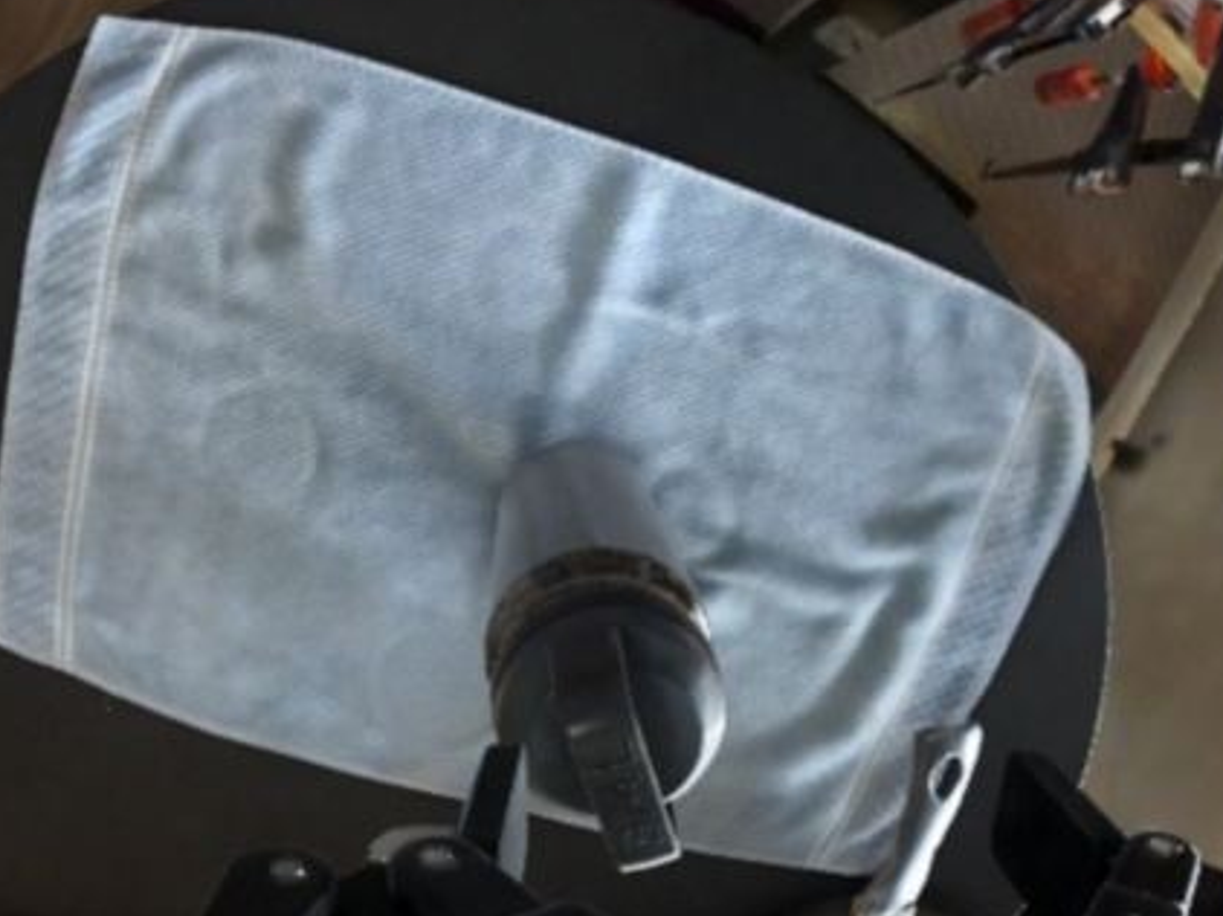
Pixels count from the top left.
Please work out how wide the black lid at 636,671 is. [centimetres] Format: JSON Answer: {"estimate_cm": 7.7}
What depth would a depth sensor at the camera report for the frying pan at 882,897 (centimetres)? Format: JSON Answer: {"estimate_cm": 55.4}
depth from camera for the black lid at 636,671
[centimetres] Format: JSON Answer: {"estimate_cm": 26.5}
